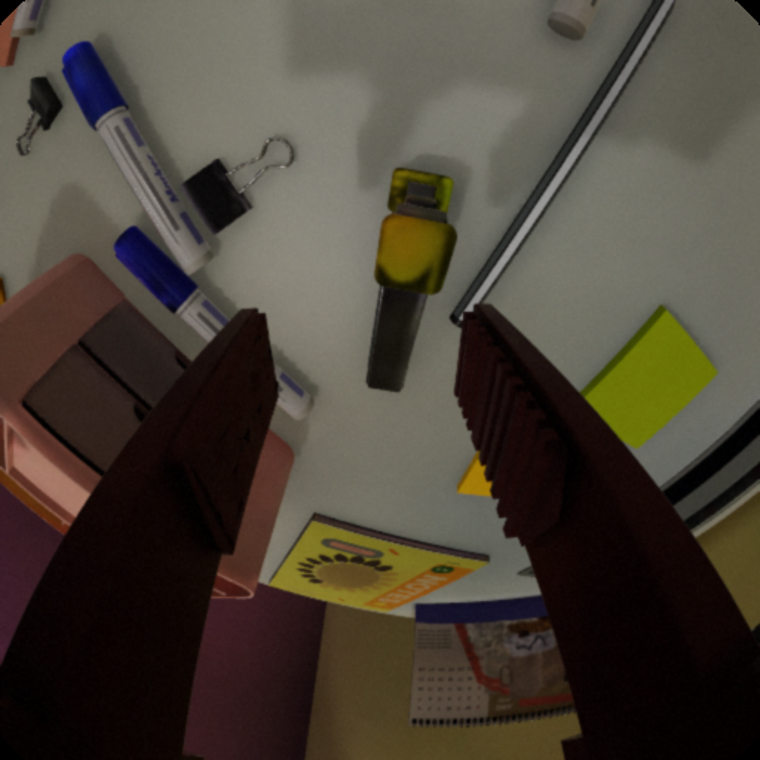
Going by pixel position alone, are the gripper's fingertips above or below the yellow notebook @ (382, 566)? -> Above
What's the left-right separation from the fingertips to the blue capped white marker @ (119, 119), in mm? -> Left: 96mm
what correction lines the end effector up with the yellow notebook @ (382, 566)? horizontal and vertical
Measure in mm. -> Right: 10mm and down: 286mm
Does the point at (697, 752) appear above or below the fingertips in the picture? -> Below
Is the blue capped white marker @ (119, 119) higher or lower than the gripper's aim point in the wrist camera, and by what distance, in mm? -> Up: 77mm
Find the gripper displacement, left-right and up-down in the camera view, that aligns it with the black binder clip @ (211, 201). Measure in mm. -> Left: 60mm and up: 33mm
